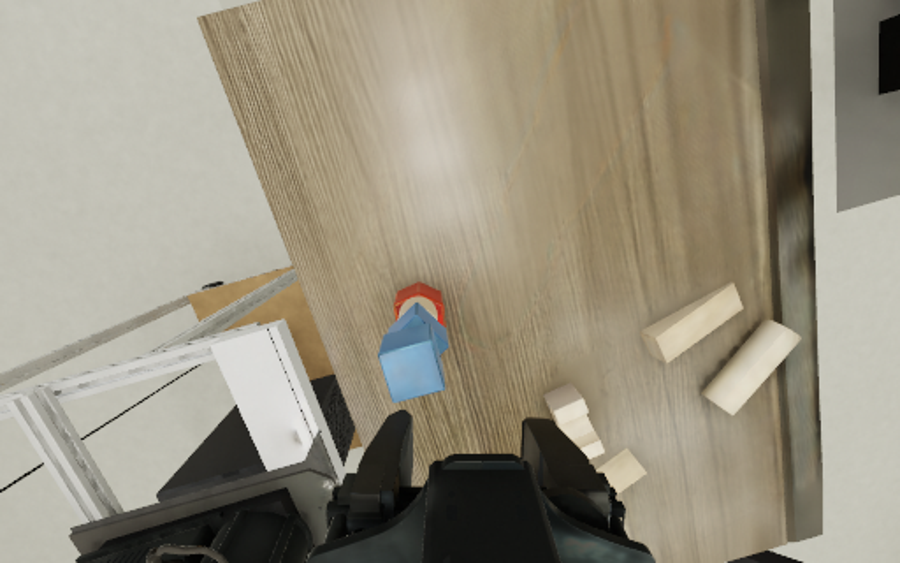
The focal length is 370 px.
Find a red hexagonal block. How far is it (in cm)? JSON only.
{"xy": [422, 292], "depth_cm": 28.6}
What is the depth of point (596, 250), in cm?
32.4
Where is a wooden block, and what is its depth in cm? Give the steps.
Location: (723, 305)
Opposite edges: (648, 349), (740, 300)
Size in pixels = sqrt((740 - 648)^2 + (349 - 300)^2) = 104 px
Real size ≈ 9.6 cm
Depth = focal length * real size / size in pixels = 370 * 9.6 / 104 = 34.2 cm
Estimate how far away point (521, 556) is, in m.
0.076
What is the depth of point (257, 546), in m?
0.305
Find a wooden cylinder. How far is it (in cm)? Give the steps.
Location: (730, 394)
Opposite edges: (717, 405), (784, 327)
Size in pixels = sqrt((784 - 717)^2 + (405 - 327)^2) = 103 px
Real size ≈ 8.9 cm
Depth = focal length * real size / size in pixels = 370 * 8.9 / 103 = 32.0 cm
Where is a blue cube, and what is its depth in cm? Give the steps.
Location: (406, 379)
Opposite edges: (401, 329), (419, 395)
Size in pixels = sqrt((419 - 401)^2 + (395 - 329)^2) = 68 px
Real size ≈ 3.9 cm
Depth = focal length * real size / size in pixels = 370 * 3.9 / 68 = 21.2 cm
